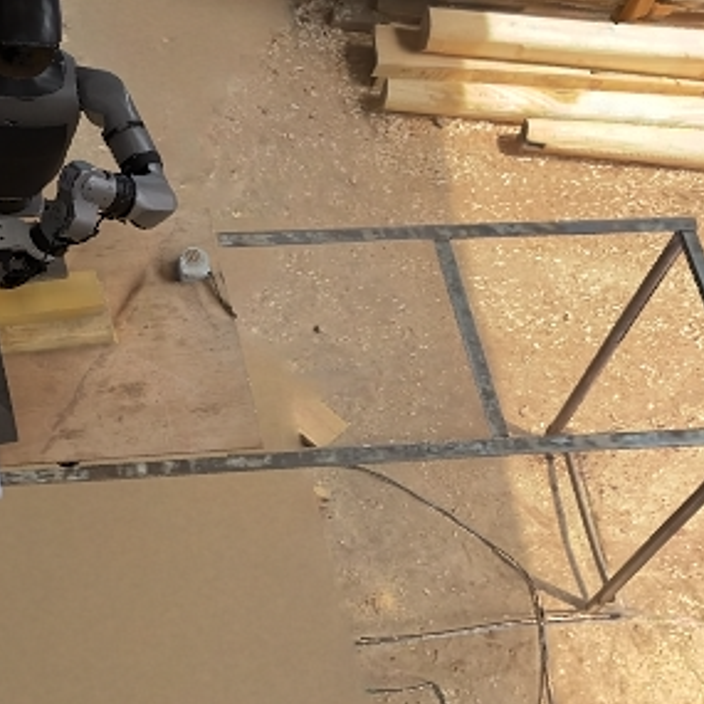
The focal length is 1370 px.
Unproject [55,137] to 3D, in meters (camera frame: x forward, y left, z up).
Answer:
(2.156, 0.459, 0.331)

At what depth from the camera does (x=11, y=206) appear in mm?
2376

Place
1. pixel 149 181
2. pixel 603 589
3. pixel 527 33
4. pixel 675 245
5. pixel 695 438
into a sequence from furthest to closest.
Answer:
pixel 527 33, pixel 603 589, pixel 675 245, pixel 695 438, pixel 149 181

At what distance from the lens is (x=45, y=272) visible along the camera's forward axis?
6.789 ft

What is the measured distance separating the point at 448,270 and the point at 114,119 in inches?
25.14

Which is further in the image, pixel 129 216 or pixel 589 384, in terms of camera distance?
pixel 589 384

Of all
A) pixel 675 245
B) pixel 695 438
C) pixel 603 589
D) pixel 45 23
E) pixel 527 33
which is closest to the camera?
pixel 45 23

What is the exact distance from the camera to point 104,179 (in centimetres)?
200.7

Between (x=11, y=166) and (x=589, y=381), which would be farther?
(x=589, y=381)

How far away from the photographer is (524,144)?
3669 millimetres

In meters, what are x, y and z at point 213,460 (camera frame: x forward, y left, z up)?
(2.101, 0.213, -0.167)

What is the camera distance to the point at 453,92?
3.665 m

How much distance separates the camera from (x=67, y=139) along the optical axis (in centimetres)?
219.0

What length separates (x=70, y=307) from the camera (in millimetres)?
2125

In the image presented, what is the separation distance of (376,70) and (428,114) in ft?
0.596

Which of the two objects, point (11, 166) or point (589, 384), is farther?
point (589, 384)

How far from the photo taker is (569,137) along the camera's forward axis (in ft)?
11.953

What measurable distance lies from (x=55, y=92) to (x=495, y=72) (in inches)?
72.39

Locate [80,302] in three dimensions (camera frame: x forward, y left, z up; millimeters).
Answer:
(2134, 421, 76)

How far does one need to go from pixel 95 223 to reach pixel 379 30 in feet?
6.107

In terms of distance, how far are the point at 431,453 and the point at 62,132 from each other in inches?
30.03

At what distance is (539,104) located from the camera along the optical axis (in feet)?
12.172

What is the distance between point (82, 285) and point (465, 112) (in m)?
1.781
